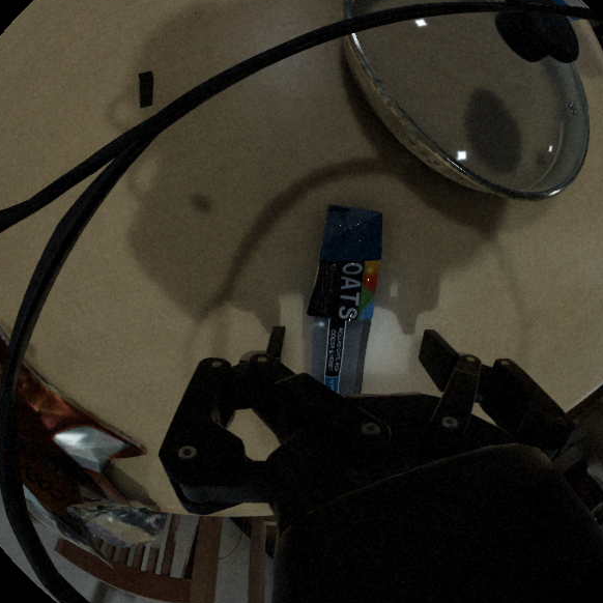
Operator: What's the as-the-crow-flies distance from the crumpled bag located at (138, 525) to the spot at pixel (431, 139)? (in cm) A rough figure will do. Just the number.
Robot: 45
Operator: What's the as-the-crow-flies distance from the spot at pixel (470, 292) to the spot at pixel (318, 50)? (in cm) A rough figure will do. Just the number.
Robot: 19
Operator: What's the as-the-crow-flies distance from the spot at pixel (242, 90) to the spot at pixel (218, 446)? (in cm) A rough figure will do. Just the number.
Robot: 18
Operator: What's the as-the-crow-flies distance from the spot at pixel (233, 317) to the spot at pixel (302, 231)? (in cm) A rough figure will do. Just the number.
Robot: 7
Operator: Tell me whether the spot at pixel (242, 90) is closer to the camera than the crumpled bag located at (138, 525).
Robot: yes
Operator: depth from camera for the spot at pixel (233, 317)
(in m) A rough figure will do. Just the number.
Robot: 0.17
